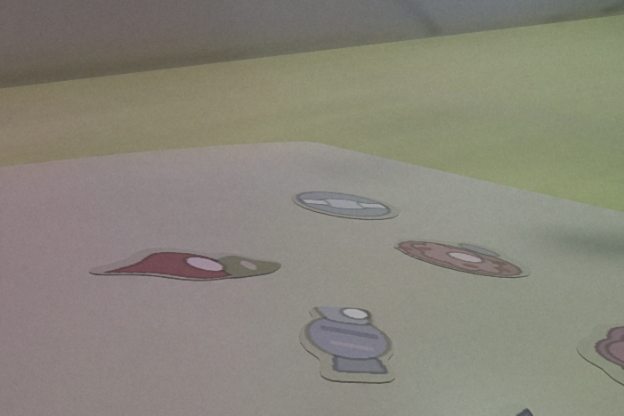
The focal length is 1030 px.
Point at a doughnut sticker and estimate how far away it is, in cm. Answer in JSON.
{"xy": [498, 265], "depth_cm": 19.9}
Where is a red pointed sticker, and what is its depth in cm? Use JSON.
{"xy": [168, 266], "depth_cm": 17.4}
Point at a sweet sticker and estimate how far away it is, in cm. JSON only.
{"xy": [351, 336], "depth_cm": 15.5}
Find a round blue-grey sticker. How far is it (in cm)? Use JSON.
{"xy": [343, 203], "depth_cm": 23.1}
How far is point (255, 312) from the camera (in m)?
0.16
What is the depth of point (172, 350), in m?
0.14
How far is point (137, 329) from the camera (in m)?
0.15
